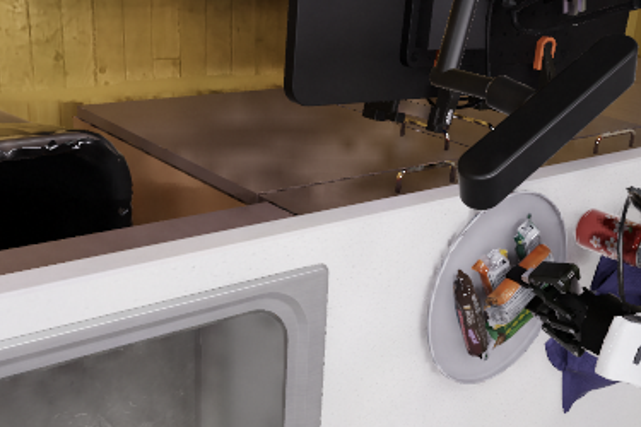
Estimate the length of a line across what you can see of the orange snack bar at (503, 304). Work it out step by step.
Actual size ≈ 5.8 cm
Edges: (487, 321), (521, 287)
Apparent size = sqrt((521 - 487)^2 + (321 - 287)^2) = 48 px
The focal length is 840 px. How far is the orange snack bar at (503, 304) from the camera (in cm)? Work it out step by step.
Distance = focal length * actual size / apparent size = 840 * 5.8 / 48 = 101.5 cm
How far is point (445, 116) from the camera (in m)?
0.981
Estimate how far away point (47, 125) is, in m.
1.070
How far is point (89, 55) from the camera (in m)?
1.531
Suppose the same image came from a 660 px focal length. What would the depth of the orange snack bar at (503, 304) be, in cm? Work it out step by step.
Distance = focal length * actual size / apparent size = 660 * 5.8 / 48 = 79.8 cm
